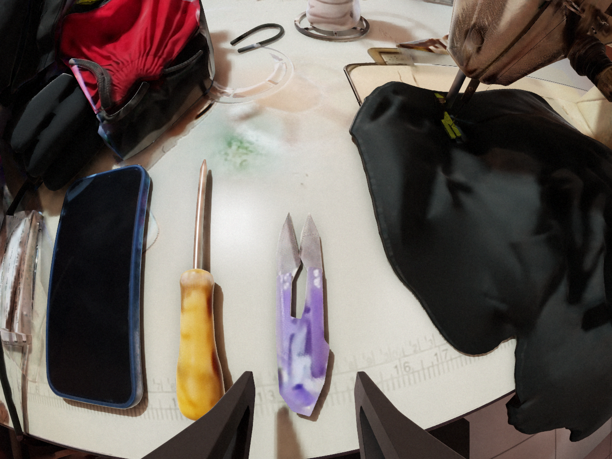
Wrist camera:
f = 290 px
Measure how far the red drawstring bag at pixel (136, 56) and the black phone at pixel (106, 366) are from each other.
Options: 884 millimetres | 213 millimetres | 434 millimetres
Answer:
213 millimetres
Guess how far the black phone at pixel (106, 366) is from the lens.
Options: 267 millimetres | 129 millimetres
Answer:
129 millimetres
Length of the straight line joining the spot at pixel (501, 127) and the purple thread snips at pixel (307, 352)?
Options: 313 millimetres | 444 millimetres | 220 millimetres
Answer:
220 millimetres
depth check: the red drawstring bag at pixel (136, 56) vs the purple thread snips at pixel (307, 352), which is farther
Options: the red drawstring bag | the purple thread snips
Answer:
the red drawstring bag
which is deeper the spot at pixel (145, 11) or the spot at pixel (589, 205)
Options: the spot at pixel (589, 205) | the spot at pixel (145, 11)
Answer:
the spot at pixel (145, 11)
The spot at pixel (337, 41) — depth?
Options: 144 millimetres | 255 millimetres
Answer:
255 millimetres
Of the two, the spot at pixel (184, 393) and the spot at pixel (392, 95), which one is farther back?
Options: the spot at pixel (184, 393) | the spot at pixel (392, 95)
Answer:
the spot at pixel (392, 95)
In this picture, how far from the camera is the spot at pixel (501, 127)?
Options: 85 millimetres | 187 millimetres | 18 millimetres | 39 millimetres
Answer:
187 millimetres
